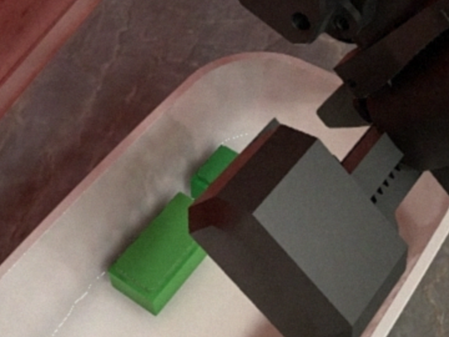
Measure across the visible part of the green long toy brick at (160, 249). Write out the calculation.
Real size ≈ 3.6 cm
Edge pixels: (142, 233), (189, 275)
Size in pixels = √((189 - 142)² + (275 - 233)²) = 63 px
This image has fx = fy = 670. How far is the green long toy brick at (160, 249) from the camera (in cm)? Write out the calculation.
Distance = focal length · real size / size in pixels = 670 · 3.6 / 63 = 38.3 cm
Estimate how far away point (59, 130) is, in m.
0.439
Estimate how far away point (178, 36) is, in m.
0.485
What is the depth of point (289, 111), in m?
0.411
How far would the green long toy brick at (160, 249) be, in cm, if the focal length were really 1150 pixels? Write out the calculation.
Distance = focal length · real size / size in pixels = 1150 · 3.6 / 63 = 65.7 cm
